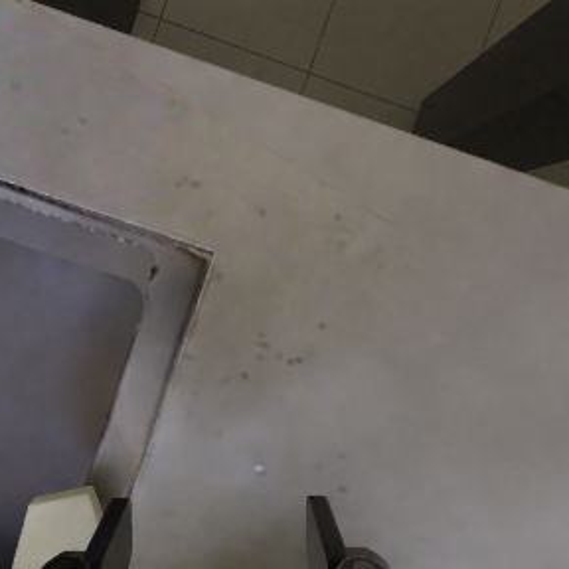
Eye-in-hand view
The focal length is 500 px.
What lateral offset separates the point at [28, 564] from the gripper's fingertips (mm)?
81 millimeters to the left
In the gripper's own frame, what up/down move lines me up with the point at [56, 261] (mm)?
82 millimeters up
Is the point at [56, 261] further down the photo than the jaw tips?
No
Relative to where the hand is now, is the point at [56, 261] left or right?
Left
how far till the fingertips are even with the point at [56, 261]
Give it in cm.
About 25.9 centimeters
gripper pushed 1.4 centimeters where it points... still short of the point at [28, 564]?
Yes
